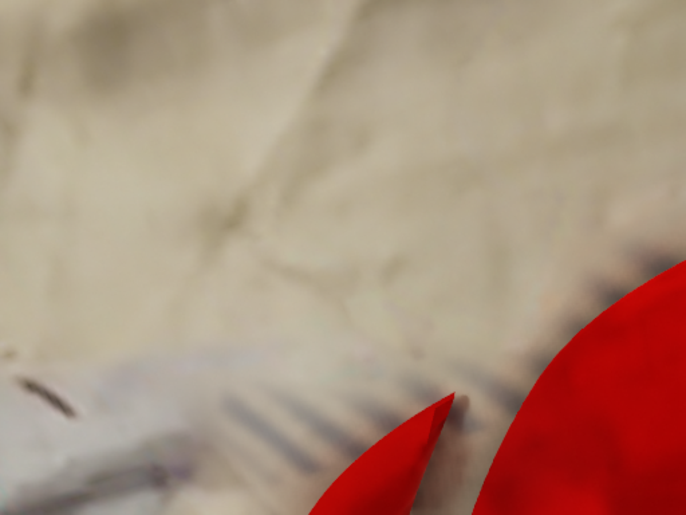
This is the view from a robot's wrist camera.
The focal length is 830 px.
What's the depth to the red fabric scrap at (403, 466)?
About 10.4cm.
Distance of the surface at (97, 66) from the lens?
About 9.3cm.
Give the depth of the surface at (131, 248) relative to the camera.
About 10.2cm.
